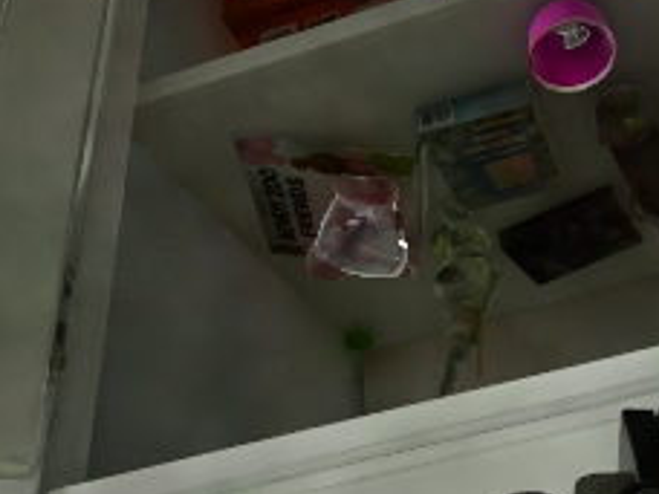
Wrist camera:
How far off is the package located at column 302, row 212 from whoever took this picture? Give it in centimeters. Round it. 68 centimeters
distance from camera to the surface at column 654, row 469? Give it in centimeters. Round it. 13 centimeters
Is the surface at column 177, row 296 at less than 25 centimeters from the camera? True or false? false
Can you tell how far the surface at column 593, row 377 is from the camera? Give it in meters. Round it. 0.31 meters
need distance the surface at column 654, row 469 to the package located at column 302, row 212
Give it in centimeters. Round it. 56 centimeters
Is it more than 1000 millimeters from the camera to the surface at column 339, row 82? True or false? false
